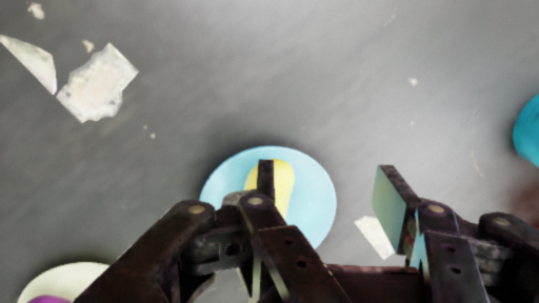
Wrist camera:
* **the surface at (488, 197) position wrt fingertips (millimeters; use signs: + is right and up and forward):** (+158, -74, +121)
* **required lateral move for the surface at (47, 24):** left
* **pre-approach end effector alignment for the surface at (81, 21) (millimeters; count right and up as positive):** (-133, +66)
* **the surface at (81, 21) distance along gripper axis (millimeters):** 77
